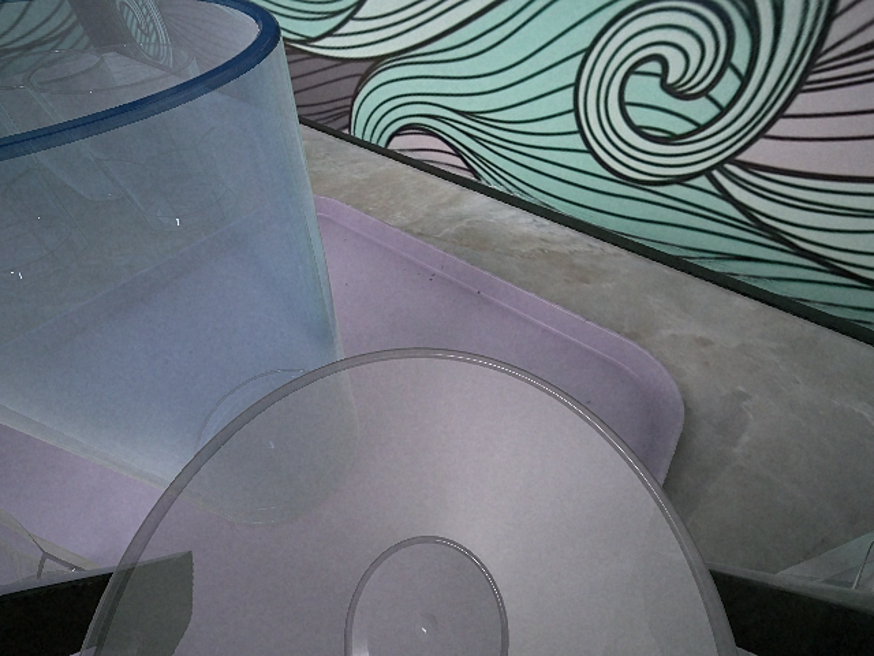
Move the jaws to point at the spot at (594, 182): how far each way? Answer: Right by 4.7 inches, then up by 6.5 inches
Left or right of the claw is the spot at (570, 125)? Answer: Right
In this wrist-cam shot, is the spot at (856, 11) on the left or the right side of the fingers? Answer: Right
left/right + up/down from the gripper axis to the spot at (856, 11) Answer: Right by 7.6 inches, then up by 7.6 inches
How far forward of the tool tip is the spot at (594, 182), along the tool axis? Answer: About 8.2 inches
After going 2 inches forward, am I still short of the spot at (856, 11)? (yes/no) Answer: Yes
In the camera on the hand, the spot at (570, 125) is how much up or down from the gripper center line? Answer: Up by 7.9 inches
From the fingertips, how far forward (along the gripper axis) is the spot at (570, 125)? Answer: About 7.6 inches
